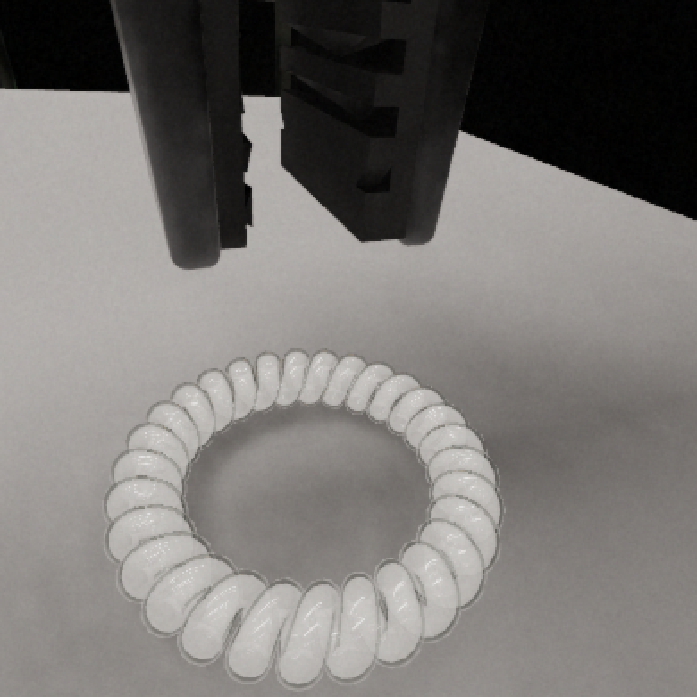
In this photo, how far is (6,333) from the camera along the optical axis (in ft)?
0.319

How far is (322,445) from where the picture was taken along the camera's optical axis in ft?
0.256

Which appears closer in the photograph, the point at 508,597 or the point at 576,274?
the point at 508,597

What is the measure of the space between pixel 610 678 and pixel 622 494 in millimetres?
29

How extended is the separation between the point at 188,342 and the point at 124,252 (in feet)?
0.161

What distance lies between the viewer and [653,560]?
0.213 feet

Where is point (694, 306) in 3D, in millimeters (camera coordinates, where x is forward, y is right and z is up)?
(130, 93, 11)

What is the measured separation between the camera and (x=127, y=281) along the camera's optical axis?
119 mm

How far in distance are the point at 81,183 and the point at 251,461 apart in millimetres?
152

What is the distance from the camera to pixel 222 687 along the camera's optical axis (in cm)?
4.9

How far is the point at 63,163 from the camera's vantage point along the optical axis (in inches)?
7.72

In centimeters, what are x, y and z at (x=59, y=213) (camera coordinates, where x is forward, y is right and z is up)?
(15.2, -8.9, 4.2)

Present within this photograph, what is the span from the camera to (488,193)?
20.5cm

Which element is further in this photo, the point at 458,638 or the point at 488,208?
the point at 488,208

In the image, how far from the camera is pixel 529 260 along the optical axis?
14.9 centimetres

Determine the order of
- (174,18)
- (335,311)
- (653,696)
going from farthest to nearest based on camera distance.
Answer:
(335,311)
(653,696)
(174,18)

